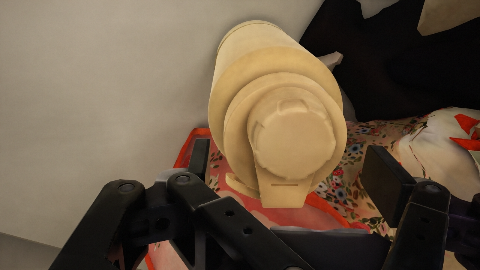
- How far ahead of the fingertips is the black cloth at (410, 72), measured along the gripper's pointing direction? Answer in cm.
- approx. 17.9 cm
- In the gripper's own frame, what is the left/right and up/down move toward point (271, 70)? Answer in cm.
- 0.4 cm left, then 3.4 cm up
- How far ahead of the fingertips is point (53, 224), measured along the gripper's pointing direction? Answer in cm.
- approx. 24.1 cm
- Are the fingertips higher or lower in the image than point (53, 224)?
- higher
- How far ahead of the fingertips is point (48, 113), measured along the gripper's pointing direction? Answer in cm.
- approx. 24.0 cm
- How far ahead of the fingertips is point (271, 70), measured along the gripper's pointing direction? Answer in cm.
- approx. 4.0 cm
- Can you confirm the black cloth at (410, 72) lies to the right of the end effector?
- yep
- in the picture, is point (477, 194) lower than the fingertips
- yep
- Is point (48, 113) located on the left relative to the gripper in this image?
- yep
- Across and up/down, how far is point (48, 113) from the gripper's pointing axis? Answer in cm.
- 25.7 cm left, then 6.3 cm down
